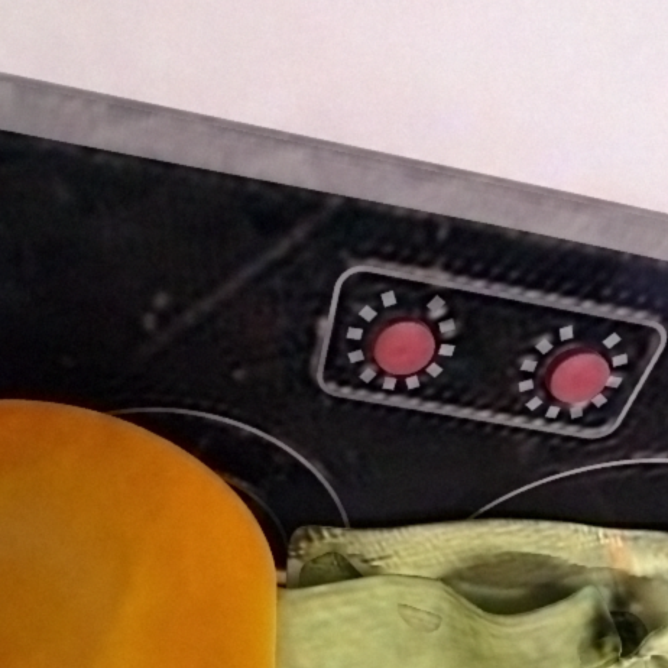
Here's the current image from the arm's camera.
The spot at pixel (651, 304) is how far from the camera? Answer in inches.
4
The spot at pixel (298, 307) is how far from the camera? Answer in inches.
4
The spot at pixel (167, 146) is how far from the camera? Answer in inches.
3
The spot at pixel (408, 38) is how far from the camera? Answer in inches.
3
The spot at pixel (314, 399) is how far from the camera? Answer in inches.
4
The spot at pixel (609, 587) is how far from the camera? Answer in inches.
5
